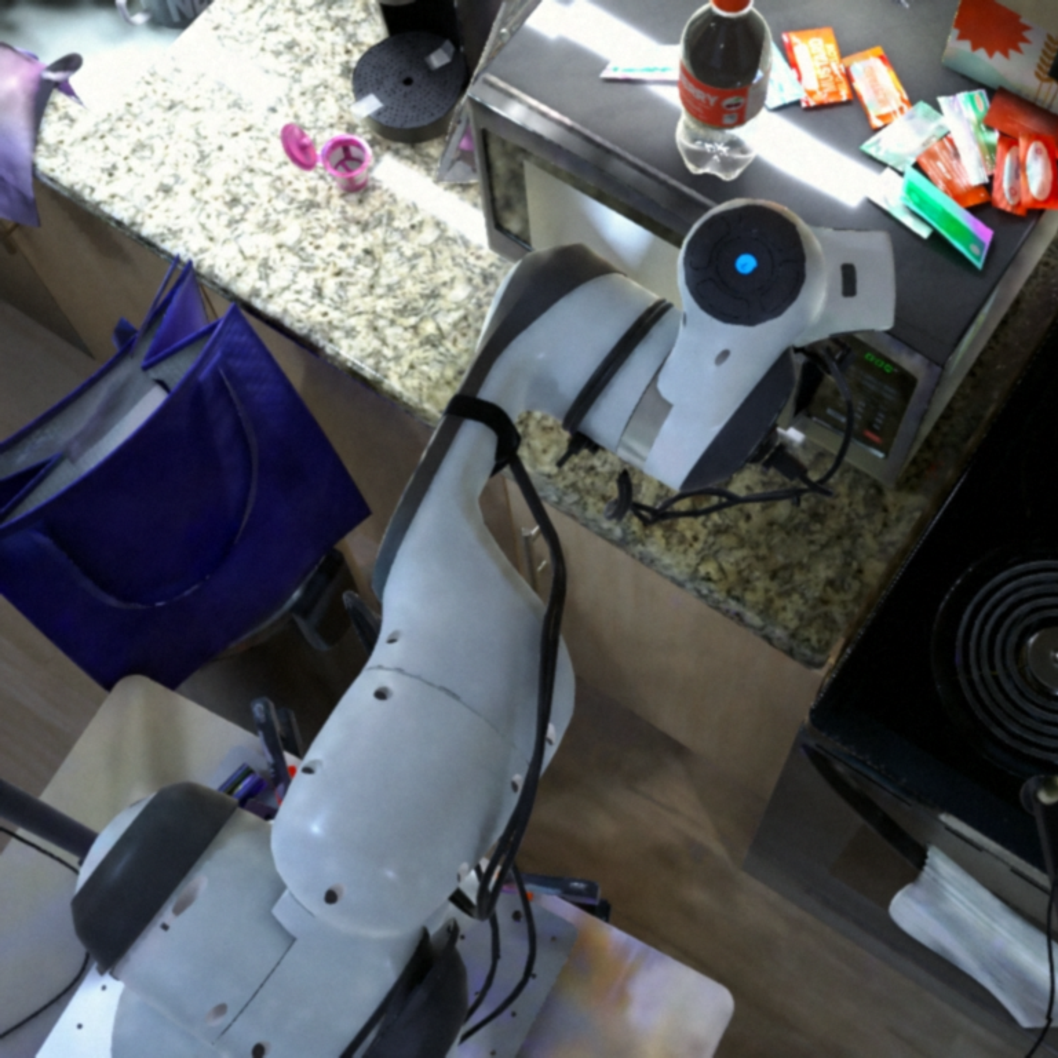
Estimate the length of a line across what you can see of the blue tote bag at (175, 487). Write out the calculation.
True size ≈ 32.5 cm
Edge pixels: (39, 630), (285, 373)
Size in pixels = √((285 - 39)² + (630 - 373)²) = 356 px
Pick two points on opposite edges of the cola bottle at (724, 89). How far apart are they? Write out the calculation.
True size ≈ 7.1 cm
Edge pixels: (677, 87), (767, 91)
Size in pixels = √((767 - 677)² + (91 - 87)²) = 90 px
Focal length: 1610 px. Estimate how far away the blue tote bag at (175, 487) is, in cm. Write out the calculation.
Distance from the camera = focal length × true size / size in pixels = 1610 × 32.5 / 356 = 147.0 cm
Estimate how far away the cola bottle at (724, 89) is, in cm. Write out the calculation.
Distance from the camera = focal length × true size / size in pixels = 1610 × 7.1 / 90 = 127.0 cm
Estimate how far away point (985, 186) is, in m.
1.38
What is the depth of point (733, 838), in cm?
232.3
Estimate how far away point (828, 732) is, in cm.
143.6
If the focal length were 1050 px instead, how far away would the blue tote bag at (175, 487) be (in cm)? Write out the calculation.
Distance from the camera = focal length × true size / size in pixels = 1050 × 32.5 / 356 = 95.9 cm
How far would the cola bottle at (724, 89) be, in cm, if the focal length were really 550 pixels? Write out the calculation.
Distance from the camera = focal length × true size / size in pixels = 550 × 7.1 / 90 = 43.4 cm
